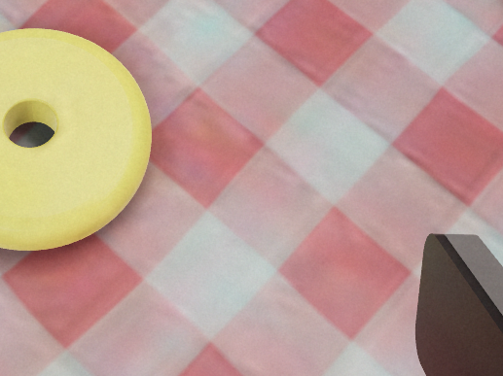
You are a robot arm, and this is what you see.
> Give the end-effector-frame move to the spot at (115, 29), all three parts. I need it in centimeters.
1.5 centimetres to the left, 0.4 centimetres up, 18.2 centimetres forward.
